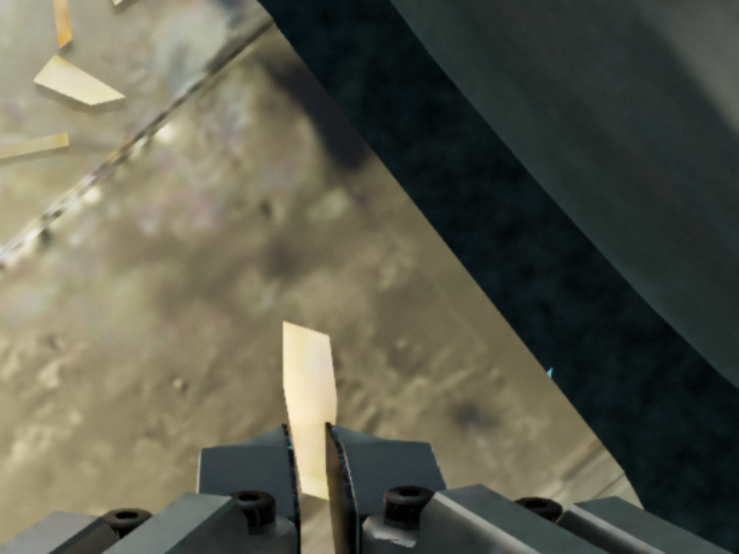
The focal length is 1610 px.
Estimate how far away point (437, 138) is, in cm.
53.2
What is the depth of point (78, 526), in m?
0.15
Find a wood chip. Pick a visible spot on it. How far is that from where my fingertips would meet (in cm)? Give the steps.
Where the fingertips would meet: at (304, 435), depth ≈ 23.9 cm
Wood chip: at (313, 374), depth ≈ 23.2 cm
Forward = object depth - fingertip depth = 23.2 - 23.9 = -0.7 cm
Right of the fingertips ≈ 0.1 cm
Down from the fingertips ≈ -0.9 cm
Straight-line distance = √(forward² + right² + down²) = √((-0.7)² + 0.1² + (-0.9)²) = 1.1 cm
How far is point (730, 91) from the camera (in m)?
0.31
